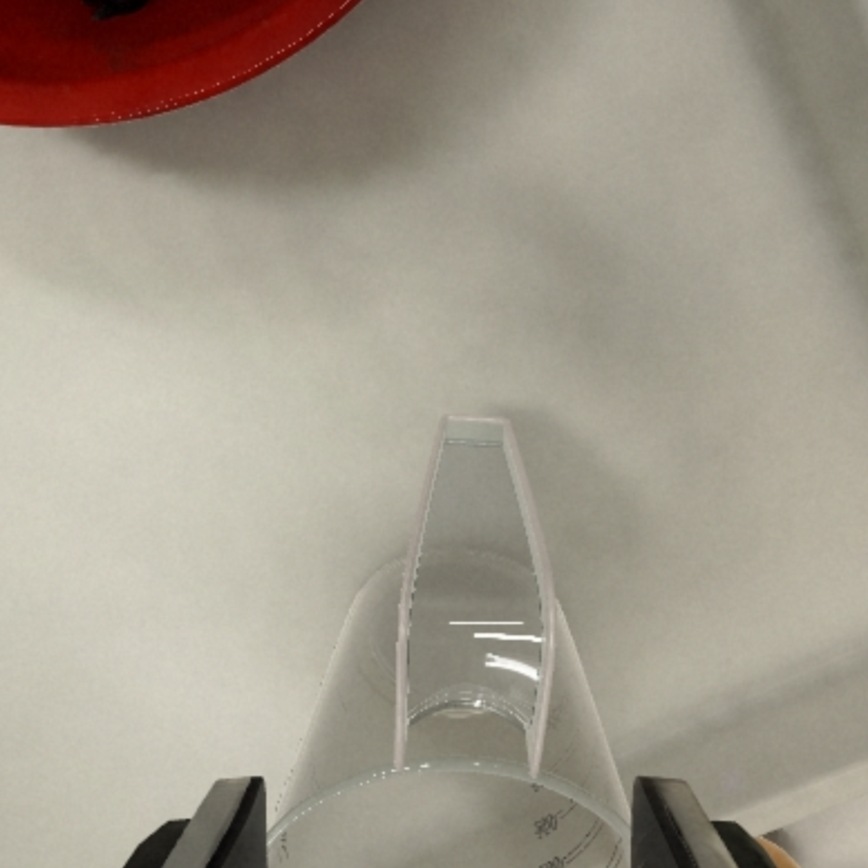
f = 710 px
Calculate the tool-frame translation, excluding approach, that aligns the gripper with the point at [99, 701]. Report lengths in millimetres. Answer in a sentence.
To line the gripper up with the point at [99, 701] in its own frame, it should move 112 mm to the left and 36 mm down.

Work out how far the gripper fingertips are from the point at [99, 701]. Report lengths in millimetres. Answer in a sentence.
It's 168 mm.

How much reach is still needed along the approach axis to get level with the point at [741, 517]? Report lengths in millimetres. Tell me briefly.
Around 98 mm to go.

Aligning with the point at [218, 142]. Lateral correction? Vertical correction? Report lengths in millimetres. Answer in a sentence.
It needs 56 mm to the left and 123 mm up.

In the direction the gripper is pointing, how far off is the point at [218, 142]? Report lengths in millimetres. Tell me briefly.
67 mm ahead.

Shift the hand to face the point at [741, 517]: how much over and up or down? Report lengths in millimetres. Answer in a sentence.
Move the gripper 82 mm to the right and 27 mm up.

